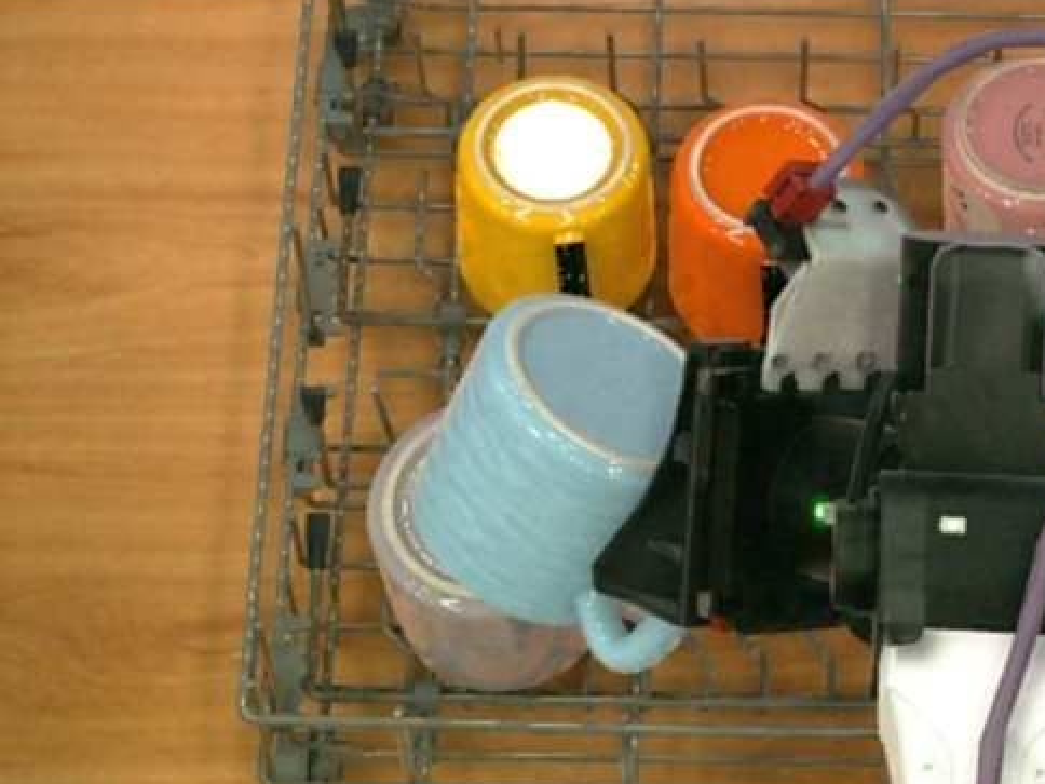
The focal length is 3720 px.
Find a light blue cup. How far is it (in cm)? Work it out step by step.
Location: (540, 402)
Edge pixels: (519, 617), (661, 332)
Span in the image = sqrt((661 - 519)**2 + (617 - 332)**2) = 318 px
Physical span ~ 12.1 cm
Depth = focal length * physical span / span in the image = 3720 * 12.1 / 318 = 141.5 cm
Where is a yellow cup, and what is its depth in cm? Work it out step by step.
Location: (523, 167)
Edge pixels: (455, 197), (651, 190)
Span in the image = sqrt((651 - 455)**2 + (197 - 190)**2) = 196 px
Physical span ~ 8.5 cm
Depth = focal length * physical span / span in the image = 3720 * 8.5 / 196 = 161.3 cm
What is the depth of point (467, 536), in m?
1.377
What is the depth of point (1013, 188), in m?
1.569
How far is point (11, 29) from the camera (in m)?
1.790
